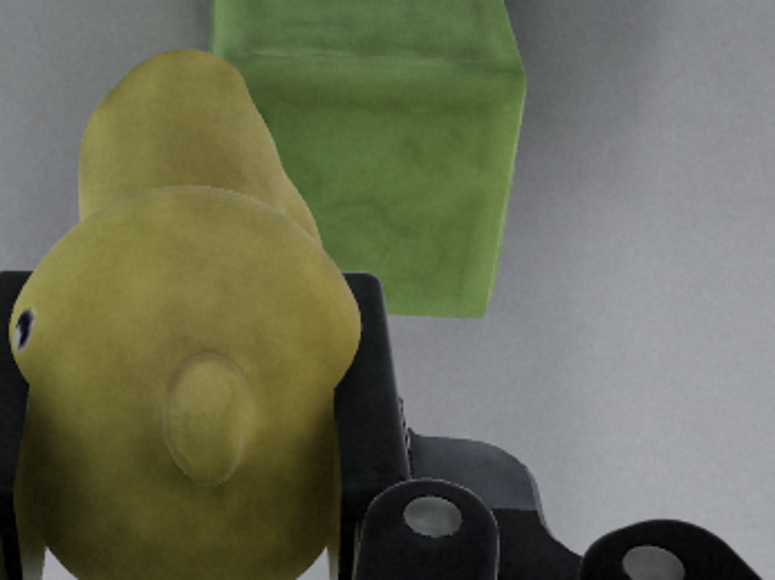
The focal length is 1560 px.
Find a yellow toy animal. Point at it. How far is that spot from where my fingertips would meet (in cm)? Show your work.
Where the fingertips would meet: pixel (187, 330), depth ≈ 18.1 cm
Yellow toy animal: pixel (133, 348), depth ≈ 14.9 cm
Forward = object depth − fingertip depth = 14.9 − 18.1 = -3.2 cm
Right of the fingertips ≈ -0.4 cm
Down from the fingertips ≈ 0.0 cm
Distance = √(forward² + right² + down²) = √((-3.2)² + (-0.4)² + 0.0²) = 3.2 cm
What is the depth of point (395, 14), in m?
0.281
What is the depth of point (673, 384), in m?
0.371
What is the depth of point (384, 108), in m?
0.270
